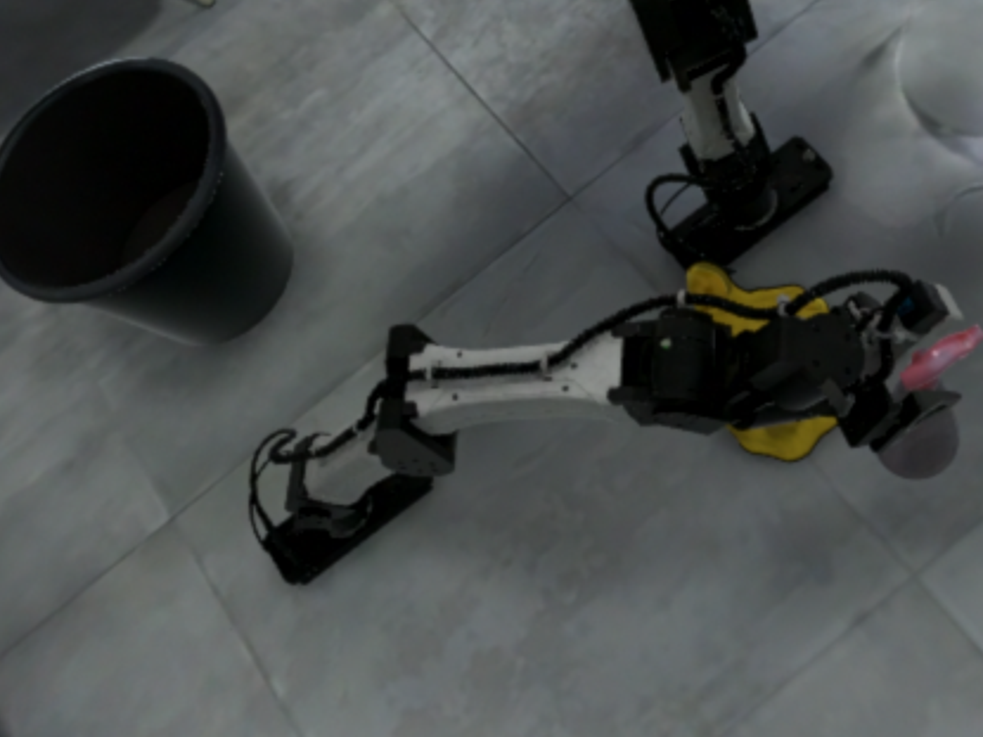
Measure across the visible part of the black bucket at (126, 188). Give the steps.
Real span ~ 28.8 cm
Edge pixels: (111, 317), (184, 66)
Span in pixels = sqrt((184 - 111)**2 + (317 - 66)**2) = 261 px
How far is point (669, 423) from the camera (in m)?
0.935
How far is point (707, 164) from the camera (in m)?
1.268
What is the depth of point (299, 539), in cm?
138.4
